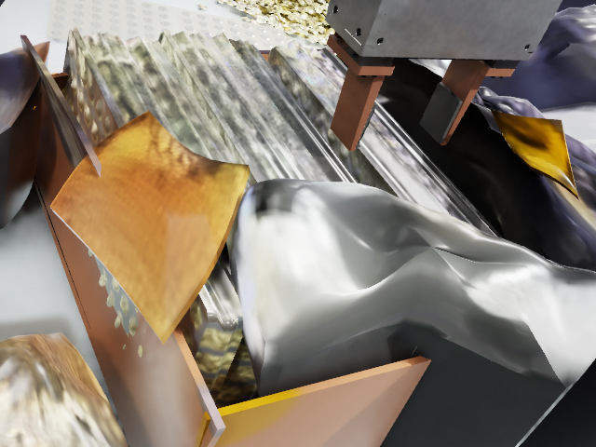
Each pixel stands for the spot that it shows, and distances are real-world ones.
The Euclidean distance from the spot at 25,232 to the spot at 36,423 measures 21.0 cm.
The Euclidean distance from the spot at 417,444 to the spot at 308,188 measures 16.7 cm.
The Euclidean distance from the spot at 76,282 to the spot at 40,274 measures 2.7 cm.
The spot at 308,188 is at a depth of 35.4 cm.
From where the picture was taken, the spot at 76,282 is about 47.4 cm away.
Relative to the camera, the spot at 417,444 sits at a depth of 40.8 cm.
